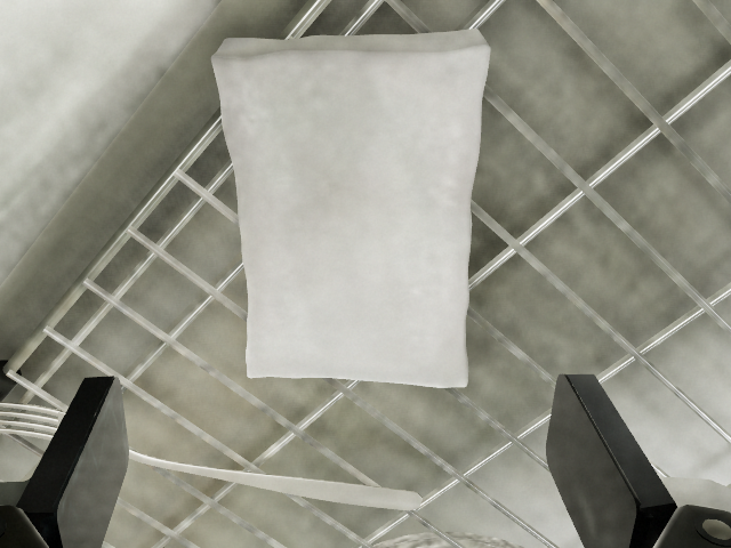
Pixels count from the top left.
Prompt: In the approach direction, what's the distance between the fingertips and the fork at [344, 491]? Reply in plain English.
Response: Approx. 8.5cm.

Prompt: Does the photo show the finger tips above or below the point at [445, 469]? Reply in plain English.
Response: In the photo, the finger tips are above the point at [445, 469].

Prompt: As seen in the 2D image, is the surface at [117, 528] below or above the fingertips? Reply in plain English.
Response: In the 2D image, the surface at [117, 528] is below the fingertips.

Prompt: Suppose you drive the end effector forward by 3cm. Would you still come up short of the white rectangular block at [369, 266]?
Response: yes

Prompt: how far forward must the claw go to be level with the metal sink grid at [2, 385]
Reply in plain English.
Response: I'd say 9.5cm.

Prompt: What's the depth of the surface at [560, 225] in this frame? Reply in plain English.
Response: The surface at [560, 225] sits about 25.4cm away.

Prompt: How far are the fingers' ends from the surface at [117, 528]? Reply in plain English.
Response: roughly 23.2cm

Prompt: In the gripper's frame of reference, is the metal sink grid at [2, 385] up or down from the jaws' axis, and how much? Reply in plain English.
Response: You need 6.6cm down.

